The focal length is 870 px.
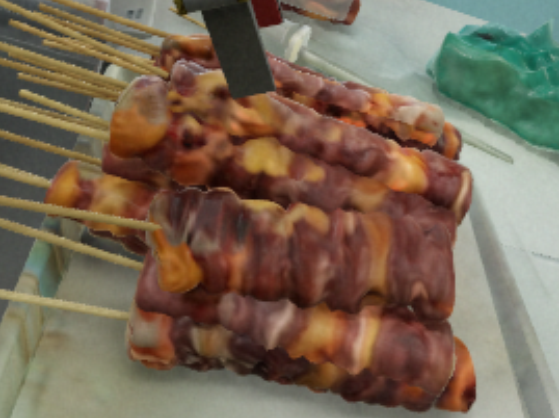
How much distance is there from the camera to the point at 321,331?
459mm

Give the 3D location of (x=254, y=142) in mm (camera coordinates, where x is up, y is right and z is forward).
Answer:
(38, -14, 502)

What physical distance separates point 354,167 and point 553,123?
510 mm

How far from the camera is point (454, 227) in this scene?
51.0cm

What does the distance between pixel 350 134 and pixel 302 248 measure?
0.093 metres

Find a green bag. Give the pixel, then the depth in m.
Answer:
[514, 84], 0.961 m

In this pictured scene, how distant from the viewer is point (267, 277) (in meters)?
0.456

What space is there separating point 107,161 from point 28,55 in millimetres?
73

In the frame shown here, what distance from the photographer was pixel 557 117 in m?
0.946

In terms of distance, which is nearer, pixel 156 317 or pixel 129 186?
pixel 156 317

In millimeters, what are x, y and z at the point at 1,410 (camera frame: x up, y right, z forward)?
(-96, -132, 415)

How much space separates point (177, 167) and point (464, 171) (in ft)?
0.576

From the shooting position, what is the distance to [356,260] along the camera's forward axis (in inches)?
18.74

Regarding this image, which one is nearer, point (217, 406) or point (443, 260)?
point (217, 406)

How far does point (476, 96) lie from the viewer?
98.9cm

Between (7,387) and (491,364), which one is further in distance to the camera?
(491,364)

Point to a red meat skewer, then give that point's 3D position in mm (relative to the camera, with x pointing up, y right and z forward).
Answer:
(368,161), at (28, 53, 513)

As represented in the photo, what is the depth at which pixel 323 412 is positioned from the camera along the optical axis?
0.477 m

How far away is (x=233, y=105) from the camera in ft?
1.646
